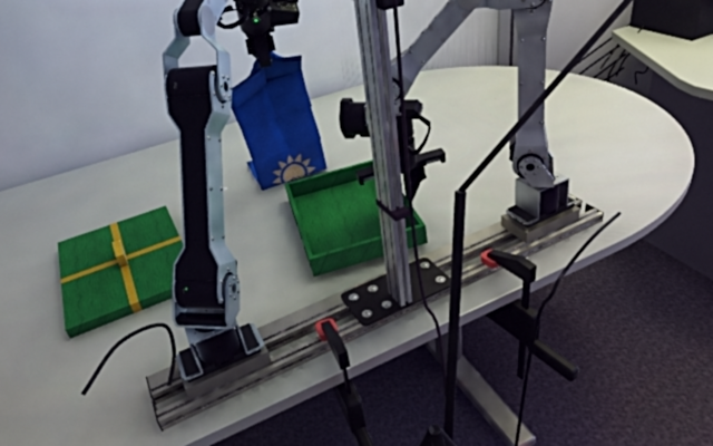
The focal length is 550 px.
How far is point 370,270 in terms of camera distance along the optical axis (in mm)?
966

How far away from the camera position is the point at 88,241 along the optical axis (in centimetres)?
111.9

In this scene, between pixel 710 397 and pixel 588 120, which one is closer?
pixel 588 120

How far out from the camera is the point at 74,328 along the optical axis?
2.983 ft

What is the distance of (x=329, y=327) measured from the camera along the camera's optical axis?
2.614 feet

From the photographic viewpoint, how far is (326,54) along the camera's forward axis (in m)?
1.62

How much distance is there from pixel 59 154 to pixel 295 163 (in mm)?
660

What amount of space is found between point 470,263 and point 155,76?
0.98 metres

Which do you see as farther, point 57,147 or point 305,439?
point 305,439

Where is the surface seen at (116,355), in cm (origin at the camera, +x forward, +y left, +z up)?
(87.1, 37.8, -20.8)

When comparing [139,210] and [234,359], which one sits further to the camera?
[139,210]

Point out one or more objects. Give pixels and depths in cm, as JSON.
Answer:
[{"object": "lid", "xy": [127, 255], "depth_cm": 105.9}]

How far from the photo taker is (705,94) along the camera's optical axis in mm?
1408

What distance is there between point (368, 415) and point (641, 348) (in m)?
0.85

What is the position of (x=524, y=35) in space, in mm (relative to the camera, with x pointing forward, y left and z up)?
(799, -242, 271)

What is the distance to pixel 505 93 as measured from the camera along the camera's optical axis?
5.007ft

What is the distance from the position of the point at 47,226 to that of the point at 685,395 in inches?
66.42

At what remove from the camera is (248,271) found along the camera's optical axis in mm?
1006
